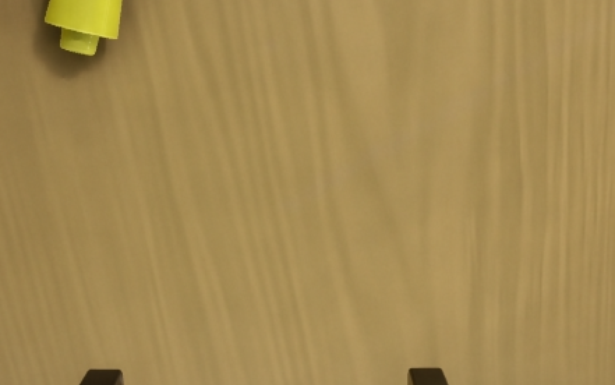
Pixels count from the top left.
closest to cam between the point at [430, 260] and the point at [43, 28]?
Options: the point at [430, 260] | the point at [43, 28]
the point at [43, 28]
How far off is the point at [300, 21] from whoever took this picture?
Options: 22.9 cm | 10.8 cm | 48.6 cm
22.9 cm
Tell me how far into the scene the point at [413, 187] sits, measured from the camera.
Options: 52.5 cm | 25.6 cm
25.6 cm
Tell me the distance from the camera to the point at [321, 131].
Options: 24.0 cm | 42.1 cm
24.0 cm
